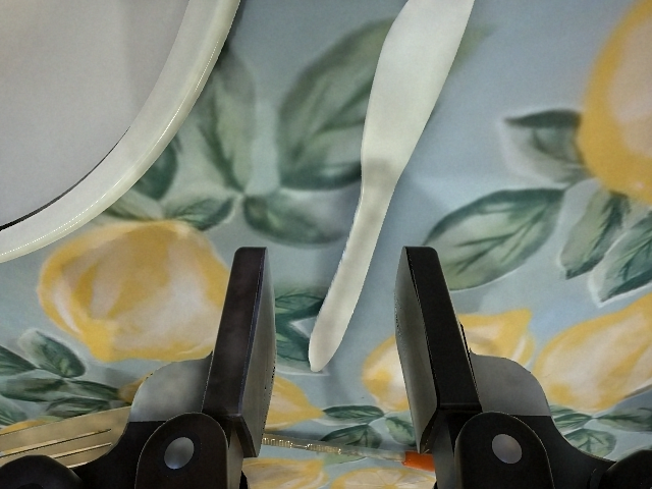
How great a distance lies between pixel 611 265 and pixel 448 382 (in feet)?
0.355

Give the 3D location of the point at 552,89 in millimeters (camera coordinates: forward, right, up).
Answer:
(99, 54, 37)

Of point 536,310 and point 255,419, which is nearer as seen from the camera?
point 255,419

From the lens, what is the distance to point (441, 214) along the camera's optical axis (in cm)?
12.5

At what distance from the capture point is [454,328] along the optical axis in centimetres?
7.5

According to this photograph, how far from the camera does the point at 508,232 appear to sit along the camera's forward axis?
5.15 inches

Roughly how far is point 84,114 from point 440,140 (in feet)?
0.265

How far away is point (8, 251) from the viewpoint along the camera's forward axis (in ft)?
0.299

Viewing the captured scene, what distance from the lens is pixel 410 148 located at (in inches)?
4.15

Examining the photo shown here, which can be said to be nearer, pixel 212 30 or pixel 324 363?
pixel 212 30

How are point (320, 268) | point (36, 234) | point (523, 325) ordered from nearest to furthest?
1. point (36, 234)
2. point (320, 268)
3. point (523, 325)

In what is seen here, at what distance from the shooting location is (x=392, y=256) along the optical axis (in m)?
0.137

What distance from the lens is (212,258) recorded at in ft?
0.446

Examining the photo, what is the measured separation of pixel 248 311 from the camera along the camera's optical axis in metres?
0.077

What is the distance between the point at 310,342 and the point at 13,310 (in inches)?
4.30

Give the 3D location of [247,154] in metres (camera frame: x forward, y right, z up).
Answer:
(0.110, -0.021, 0.024)
